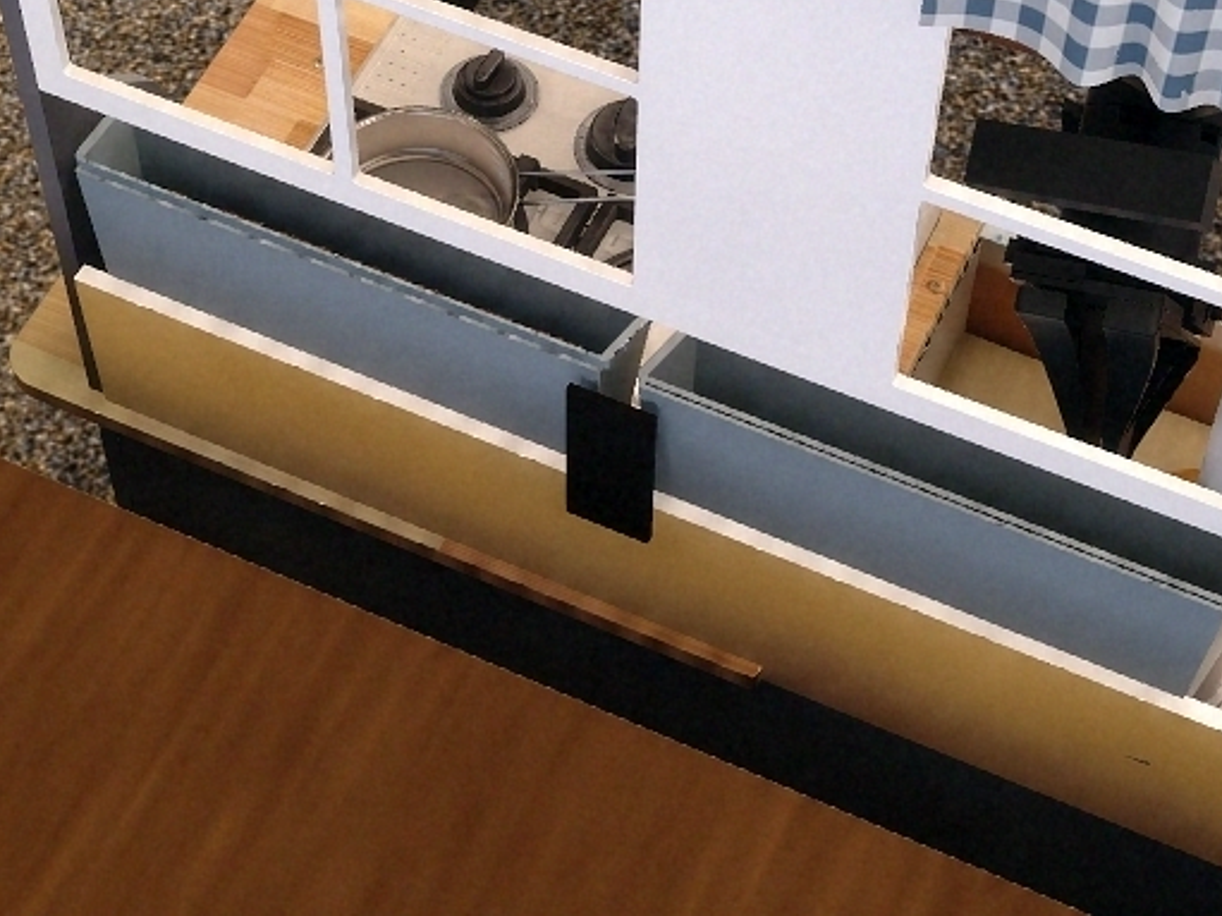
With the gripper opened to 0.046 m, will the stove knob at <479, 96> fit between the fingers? Yes
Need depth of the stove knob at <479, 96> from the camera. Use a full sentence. The camera depth at the stove knob at <479, 96> is 1.4 m.
